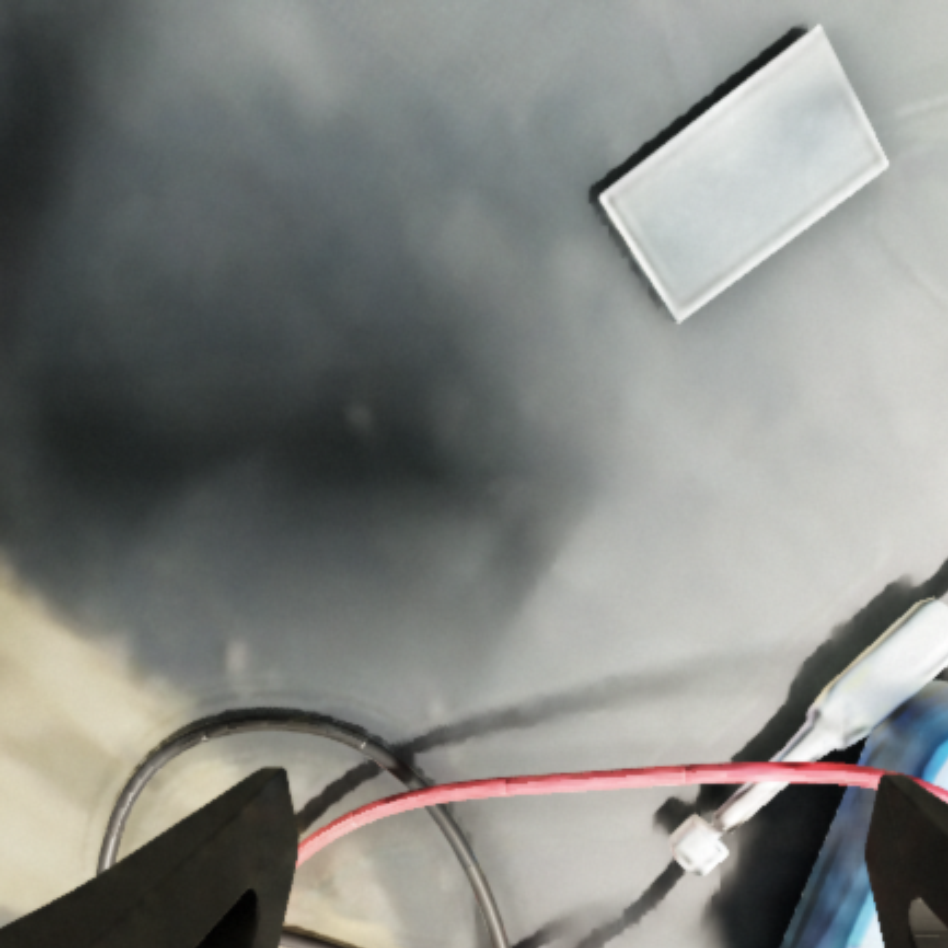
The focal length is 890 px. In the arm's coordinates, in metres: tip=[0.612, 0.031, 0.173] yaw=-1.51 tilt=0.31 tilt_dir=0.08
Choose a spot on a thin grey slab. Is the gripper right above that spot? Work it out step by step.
Thin grey slab: pixel (690, 222)
Spot straight below the gripper: (581, 641)
Error right in the image ≈ 0.021 m
Error up in the image ≈ 0.087 m
Image right, in the arm's axes = (cos(yaw), sin(yaw)) = (cos(-1.51), sin(-1.51)) = (0.061, -0.998)
Image up, in the arm's axes = (-sin(yaw), cos(yaw)) = (0.998, 0.061)
Move = error right · image right + error up · image up = 0.021 · (0.061, -0.998) + 0.087 · (0.998, 0.061) = (0.088, -0.016) m
Goal = tip + move = (0.612, 0.031) + (0.088, -0.016) = (0.700, 0.015) m
Distance to move = √(0.088² + (-0.016)²) = 0.089 m
Lined up (within 0.02 m)? 0.089 ≥ 0.02, so no
